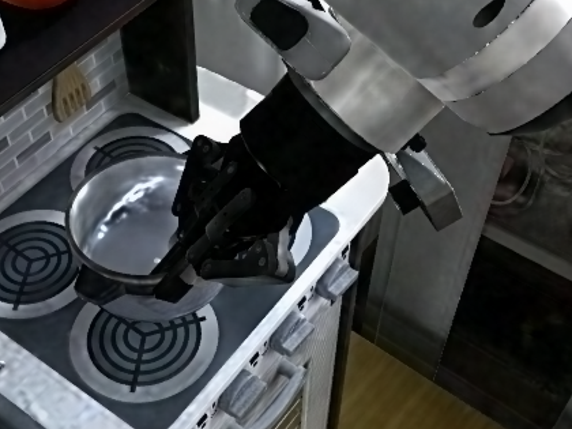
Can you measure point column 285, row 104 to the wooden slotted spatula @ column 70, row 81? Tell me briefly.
32.4 cm or so.
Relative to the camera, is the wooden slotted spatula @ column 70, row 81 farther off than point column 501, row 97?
Yes
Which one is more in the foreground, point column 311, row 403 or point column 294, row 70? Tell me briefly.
Point column 294, row 70, it seems.
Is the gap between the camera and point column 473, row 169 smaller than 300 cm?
Yes
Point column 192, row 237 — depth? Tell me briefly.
Maybe 55.6 cm.
